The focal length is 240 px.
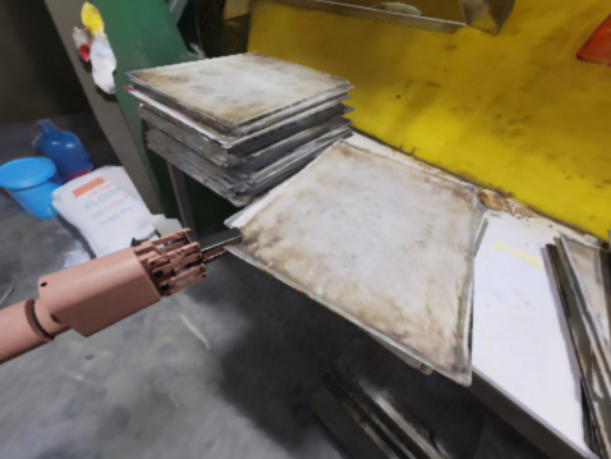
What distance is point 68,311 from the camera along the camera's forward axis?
210mm

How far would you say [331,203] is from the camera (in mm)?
425

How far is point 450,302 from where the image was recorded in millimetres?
318

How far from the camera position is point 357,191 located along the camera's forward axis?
0.464 meters

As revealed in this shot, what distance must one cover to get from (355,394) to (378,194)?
0.511 meters

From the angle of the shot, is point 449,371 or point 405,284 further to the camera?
point 405,284

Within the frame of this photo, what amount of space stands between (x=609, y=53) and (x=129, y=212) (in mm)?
1628

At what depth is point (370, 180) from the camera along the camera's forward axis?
497 mm

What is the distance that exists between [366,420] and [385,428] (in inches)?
2.65

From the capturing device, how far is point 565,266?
482mm

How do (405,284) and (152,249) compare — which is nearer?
(152,249)

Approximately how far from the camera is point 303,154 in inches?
24.10

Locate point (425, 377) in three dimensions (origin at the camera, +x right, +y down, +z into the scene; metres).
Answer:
(0.295, 0.372, 0.625)

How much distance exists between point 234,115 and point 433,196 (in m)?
0.404

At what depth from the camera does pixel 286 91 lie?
1.843 feet

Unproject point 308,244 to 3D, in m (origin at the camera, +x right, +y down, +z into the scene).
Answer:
(0.002, 0.022, 0.348)

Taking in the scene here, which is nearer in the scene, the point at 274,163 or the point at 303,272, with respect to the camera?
the point at 303,272
